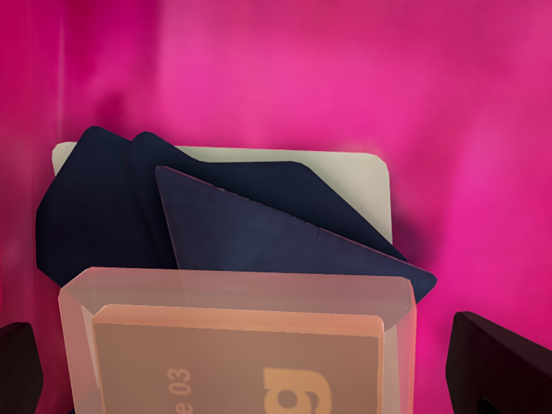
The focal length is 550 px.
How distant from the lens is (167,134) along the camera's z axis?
0.384ft

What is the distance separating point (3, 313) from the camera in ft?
0.373

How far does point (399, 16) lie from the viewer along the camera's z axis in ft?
0.339

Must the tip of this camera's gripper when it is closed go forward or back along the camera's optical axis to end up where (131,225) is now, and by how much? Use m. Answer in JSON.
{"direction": "forward", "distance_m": 0.017}

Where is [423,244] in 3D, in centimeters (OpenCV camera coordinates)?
(3.1, 0.8, 11.4)

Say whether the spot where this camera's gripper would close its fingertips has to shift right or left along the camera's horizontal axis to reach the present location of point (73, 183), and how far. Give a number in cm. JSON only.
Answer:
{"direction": "left", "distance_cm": 3.7}

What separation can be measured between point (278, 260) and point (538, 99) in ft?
0.189

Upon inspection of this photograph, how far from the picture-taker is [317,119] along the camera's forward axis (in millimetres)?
111

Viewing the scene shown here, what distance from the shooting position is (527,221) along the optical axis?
10.9 centimetres

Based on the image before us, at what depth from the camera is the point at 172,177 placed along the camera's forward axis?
0.104m

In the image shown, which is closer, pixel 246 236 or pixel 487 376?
pixel 487 376

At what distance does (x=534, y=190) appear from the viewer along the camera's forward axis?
0.107 meters

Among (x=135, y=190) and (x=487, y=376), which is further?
(x=135, y=190)

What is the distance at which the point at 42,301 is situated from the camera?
12.8 cm

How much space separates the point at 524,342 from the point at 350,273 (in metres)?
0.033

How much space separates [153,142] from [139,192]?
0.43 inches

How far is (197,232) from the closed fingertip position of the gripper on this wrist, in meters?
0.023

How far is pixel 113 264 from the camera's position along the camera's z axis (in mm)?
118

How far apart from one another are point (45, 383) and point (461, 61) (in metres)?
0.120

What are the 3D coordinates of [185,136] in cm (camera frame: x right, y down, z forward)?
(-1.9, -1.5, 11.6)

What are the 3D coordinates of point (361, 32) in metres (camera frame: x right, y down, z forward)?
(0.016, -0.034, 0.105)

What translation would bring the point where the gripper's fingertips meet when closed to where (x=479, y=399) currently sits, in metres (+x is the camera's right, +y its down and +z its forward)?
(0.037, 0.004, -0.015)

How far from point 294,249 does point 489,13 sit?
57mm

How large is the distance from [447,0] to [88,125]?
0.256 ft

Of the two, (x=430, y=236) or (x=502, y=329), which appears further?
(x=430, y=236)
